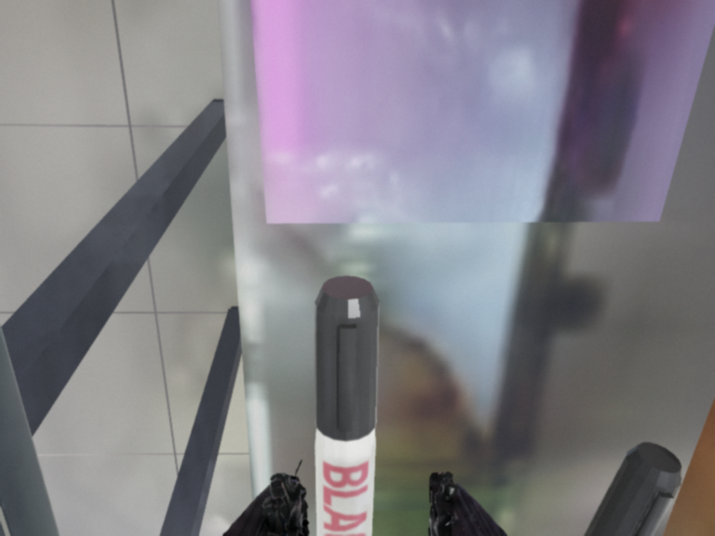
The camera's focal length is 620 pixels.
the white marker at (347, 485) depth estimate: 4.1 in
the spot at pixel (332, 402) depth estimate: 3.8 in
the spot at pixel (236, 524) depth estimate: 3.0 in
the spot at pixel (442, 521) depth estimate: 3.3 in
